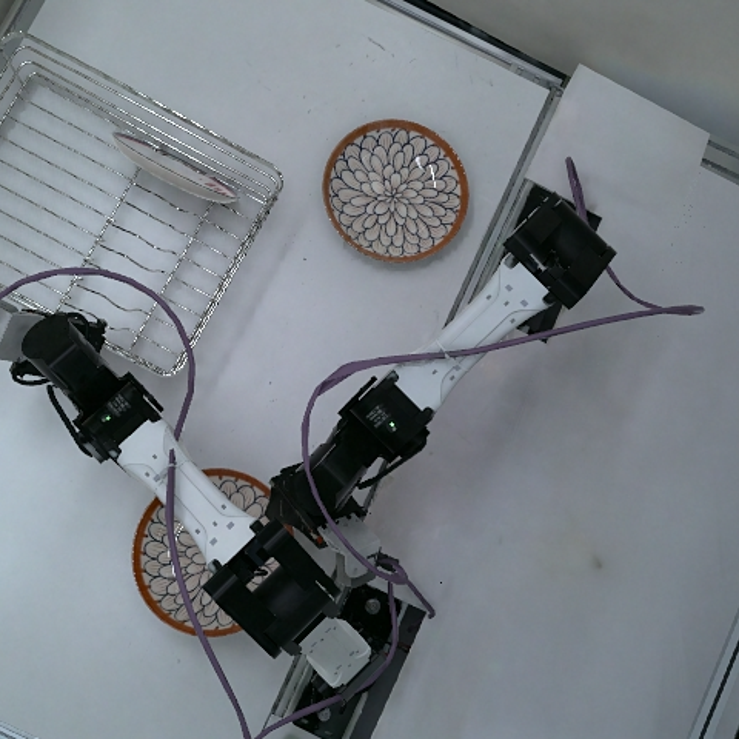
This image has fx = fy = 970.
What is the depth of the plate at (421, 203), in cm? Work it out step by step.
Real size ≈ 20.6 cm
Edge pixels: (342, 138), (447, 244)
Size in the image = √((447 − 342)² + (244 − 138)²) = 149 px
Distance from the camera = focal length × real size / size in the image = 970 × 20.6 / 149 = 134.1 cm
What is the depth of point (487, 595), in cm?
130.5
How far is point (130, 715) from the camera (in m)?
1.242
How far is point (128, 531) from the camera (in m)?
1.274
